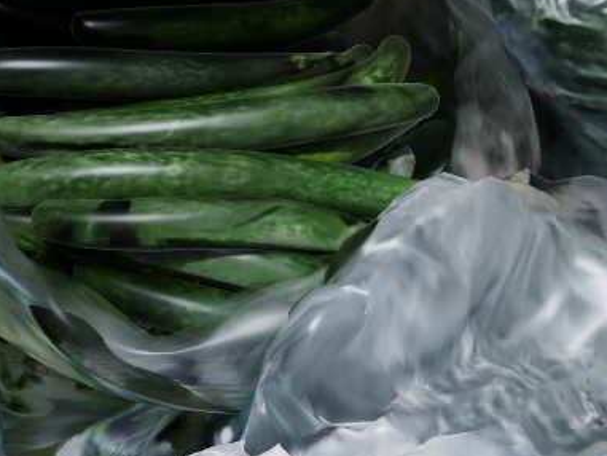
camera range to pixel 238,410: 59.2cm
the dark green cucumber at 301,11 vs pixel 407,220 nearer: pixel 407,220
pixel 575,37 depth (from camera): 92.1cm
pixel 422,437 z distance from camera: 54.3cm
viewer distance to pixel 244,428: 58.5cm
